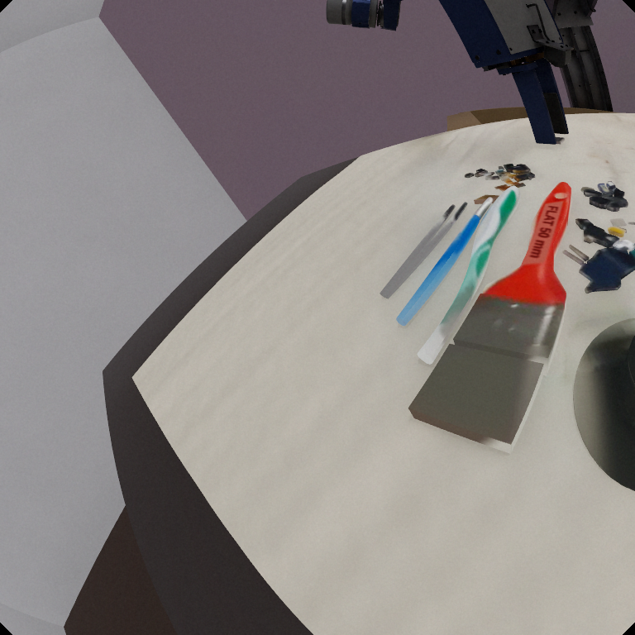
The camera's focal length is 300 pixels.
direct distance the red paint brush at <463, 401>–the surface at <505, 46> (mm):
285
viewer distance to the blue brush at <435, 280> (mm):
176
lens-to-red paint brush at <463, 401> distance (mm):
108
